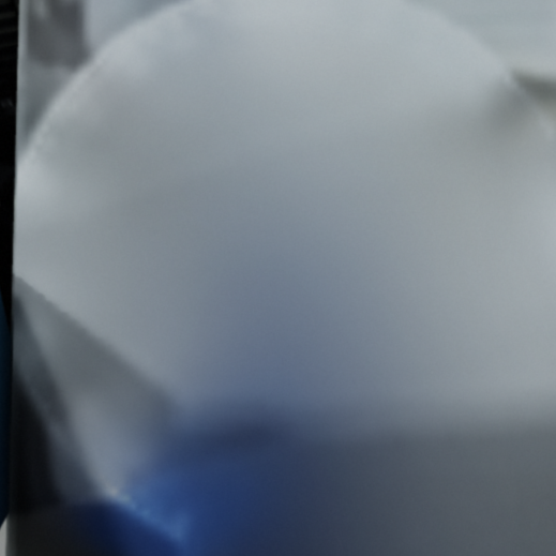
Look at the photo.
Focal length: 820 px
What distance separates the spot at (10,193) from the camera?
Roughly 24.6 cm.
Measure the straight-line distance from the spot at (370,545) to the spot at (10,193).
I get 19.9 cm.
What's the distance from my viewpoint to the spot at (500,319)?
Approximately 7.8 cm.
